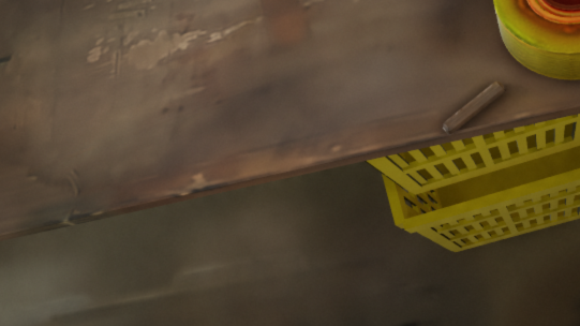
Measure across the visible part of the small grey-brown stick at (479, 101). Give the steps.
Physical span ≈ 6.6 cm
Edges: (444, 130), (502, 84)
Span in the image = sqrt((502 - 444)^2 + (130 - 84)^2) = 74 px
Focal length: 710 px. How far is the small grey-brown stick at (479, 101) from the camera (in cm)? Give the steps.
Distance = focal length * physical span / span in the image = 710 * 6.6 / 74 = 63.3 cm
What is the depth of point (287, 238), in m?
1.464
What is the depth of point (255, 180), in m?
0.714
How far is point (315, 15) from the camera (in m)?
0.759
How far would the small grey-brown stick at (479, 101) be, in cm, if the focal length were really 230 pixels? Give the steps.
Distance = focal length * physical span / span in the image = 230 * 6.6 / 74 = 20.5 cm
